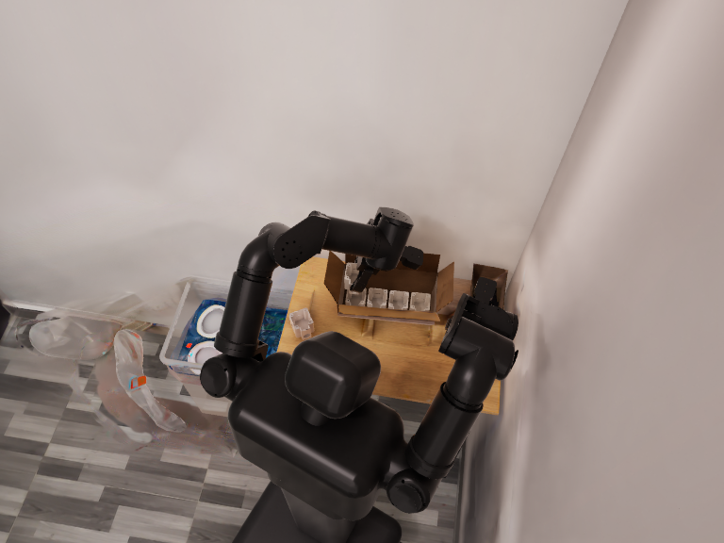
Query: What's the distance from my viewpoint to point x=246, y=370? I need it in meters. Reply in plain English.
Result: Roughly 1.25 m from the viewpoint.
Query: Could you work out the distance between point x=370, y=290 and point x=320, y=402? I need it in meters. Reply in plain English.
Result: It comes to 0.70 m.
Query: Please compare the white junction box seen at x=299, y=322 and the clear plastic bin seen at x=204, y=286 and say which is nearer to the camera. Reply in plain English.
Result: The white junction box, by the look of it.
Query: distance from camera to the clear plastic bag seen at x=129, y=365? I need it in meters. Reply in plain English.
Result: The depth is 2.20 m.
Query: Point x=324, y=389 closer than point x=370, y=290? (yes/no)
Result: yes
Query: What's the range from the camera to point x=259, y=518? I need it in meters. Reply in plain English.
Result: The camera is 1.97 m from point x=259, y=518.
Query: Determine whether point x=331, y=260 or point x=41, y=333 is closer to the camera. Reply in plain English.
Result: It looks like point x=331, y=260 is nearer.
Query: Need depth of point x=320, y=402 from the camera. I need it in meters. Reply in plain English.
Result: Close to 1.08 m.
